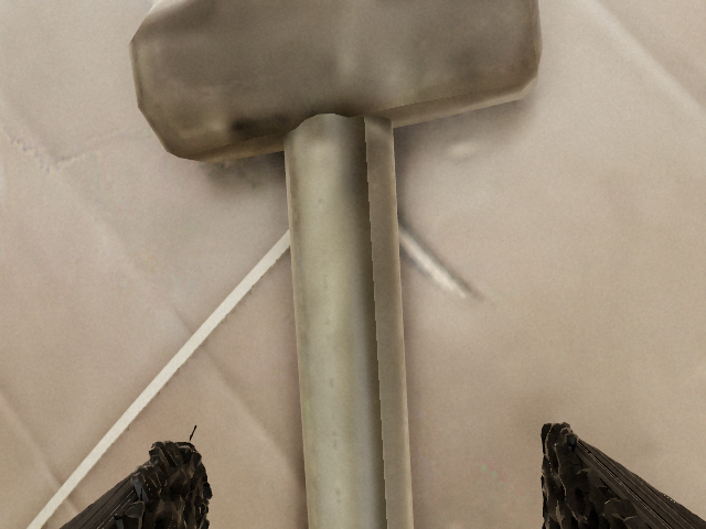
From fingertips to the white strip, what's the distance? Use centimetres.
Answer:
10.6 cm.
From fingertips to point column 62, row 355, what's the distance? Use centimetres.
Answer:
15.5 cm.
From fingertips to point column 453, row 251, what's the distance? Use centimetres.
Answer:
8.6 cm.
From fingertips to point column 586, row 87, what's the distance? Use centimetres.
Answer:
11.4 cm.
